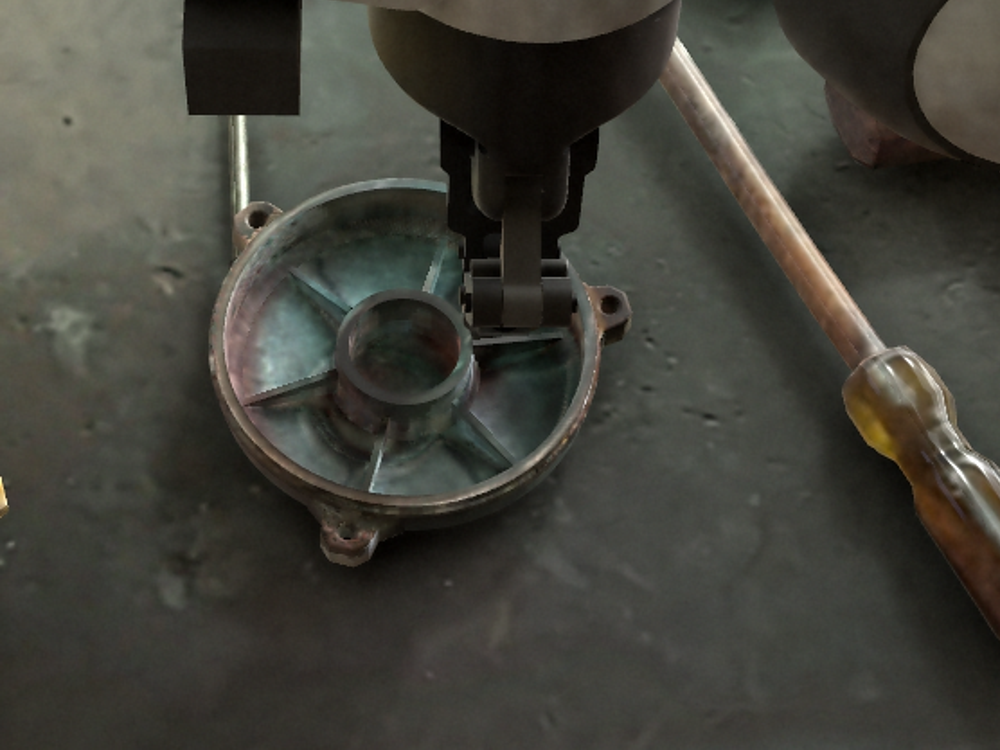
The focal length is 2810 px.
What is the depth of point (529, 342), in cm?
83.0
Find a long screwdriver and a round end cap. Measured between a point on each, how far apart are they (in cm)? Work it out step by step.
Long screwdriver: at (968, 517), depth ≈ 78.9 cm
Round end cap: at (330, 337), depth ≈ 83.3 cm
Offset in the image plane ≈ 19.0 cm
Depth offset = 83.3 − 78.9 = 4.4 cm
Straight-line distance = √(offset in the image plane² + depth offset²) = √(19.0² + 4.4²) = 19.5 cm
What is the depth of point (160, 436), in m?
0.820
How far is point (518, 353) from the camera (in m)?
0.833
